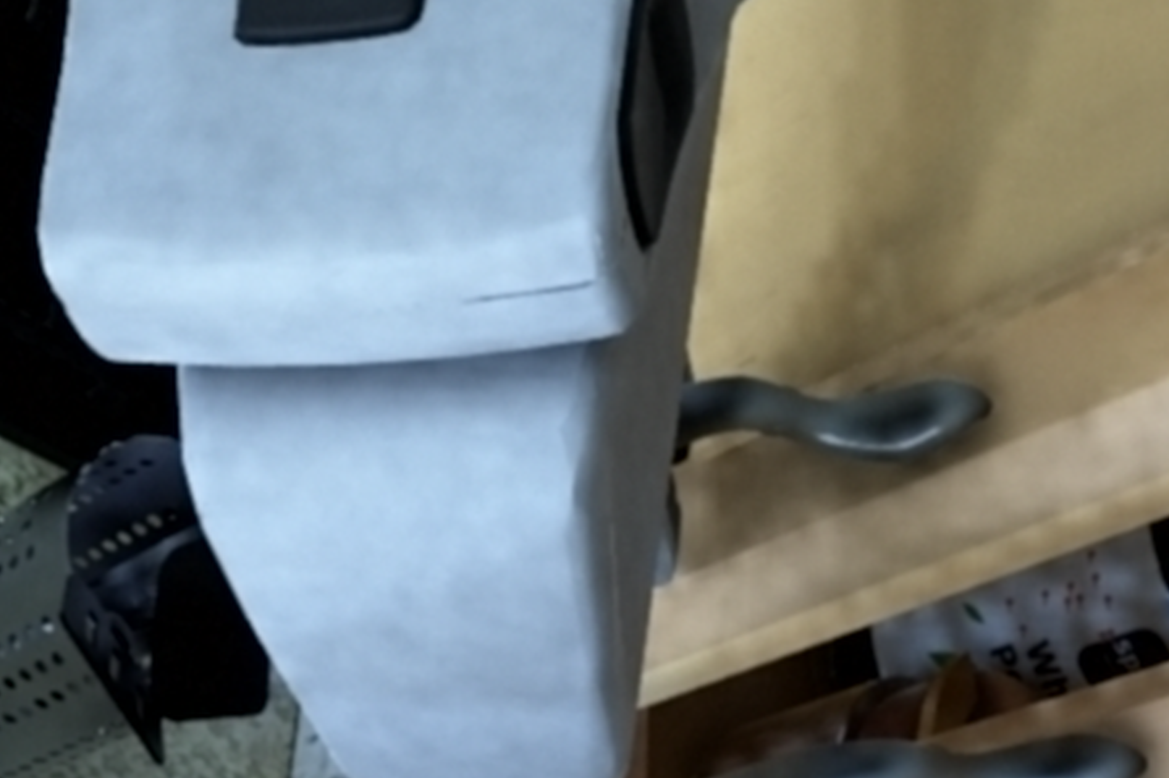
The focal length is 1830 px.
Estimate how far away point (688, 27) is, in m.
0.21
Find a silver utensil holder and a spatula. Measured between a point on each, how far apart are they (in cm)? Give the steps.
Silver utensil holder: at (24, 580), depth ≈ 78.3 cm
Spatula: at (116, 635), depth ≈ 72.0 cm
Gap across the image ≈ 6.1 cm
Depth gap = 78.3 - 72.0 = 6.3 cm
Total distance = √(gap across the image² + depth gap²) = √(6.1² + 6.3²) = 8.8 cm
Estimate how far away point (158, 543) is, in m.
0.90
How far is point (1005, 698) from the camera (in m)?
0.47
